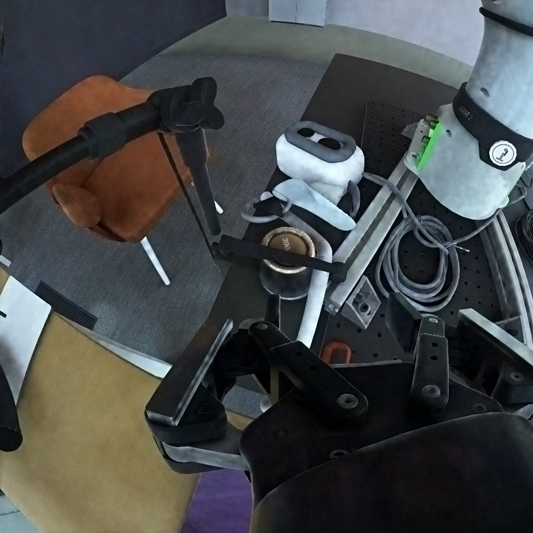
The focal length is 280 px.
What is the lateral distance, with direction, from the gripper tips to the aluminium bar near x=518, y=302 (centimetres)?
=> About 28.7 cm to the right, I think.
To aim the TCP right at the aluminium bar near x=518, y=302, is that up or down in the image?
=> Direction: down.
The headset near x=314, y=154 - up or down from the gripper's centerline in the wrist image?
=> Up.
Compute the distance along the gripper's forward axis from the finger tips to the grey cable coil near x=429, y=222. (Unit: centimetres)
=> Close to 20.7 cm.
